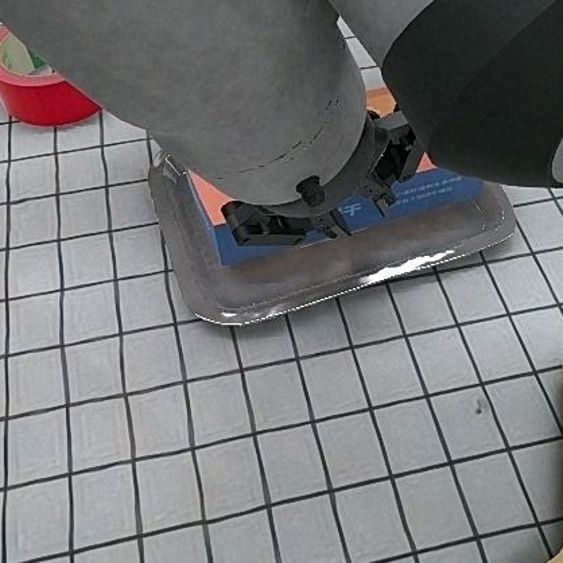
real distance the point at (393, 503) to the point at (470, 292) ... 16.6 centimetres
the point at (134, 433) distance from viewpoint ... 45.4 centimetres
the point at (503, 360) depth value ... 46.8 centimetres
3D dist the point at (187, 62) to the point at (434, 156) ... 7.5 centimetres
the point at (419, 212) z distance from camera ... 52.2 centimetres
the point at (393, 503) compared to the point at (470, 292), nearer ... The point at (393, 503)
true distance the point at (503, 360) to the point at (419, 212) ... 12.8 centimetres
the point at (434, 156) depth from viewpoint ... 19.8 centimetres
